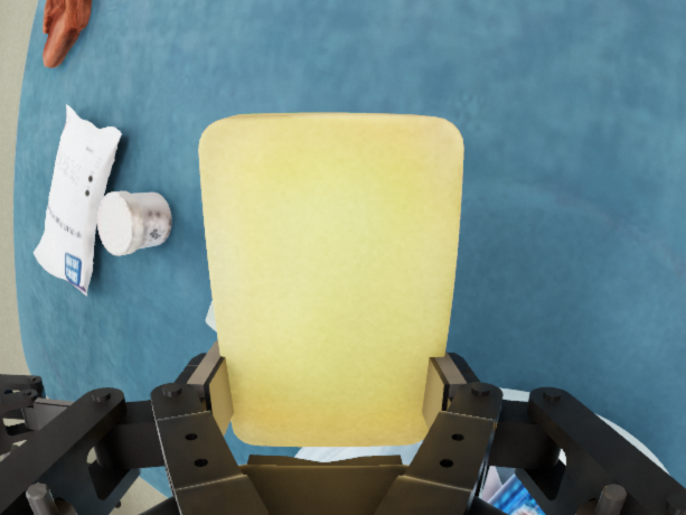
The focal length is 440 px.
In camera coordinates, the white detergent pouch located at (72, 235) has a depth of 40 cm.
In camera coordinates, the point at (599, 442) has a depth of 8 cm.
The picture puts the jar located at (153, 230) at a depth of 35 cm.
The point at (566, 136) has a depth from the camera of 23 cm.
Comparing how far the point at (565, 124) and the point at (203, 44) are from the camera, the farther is the point at (203, 44).
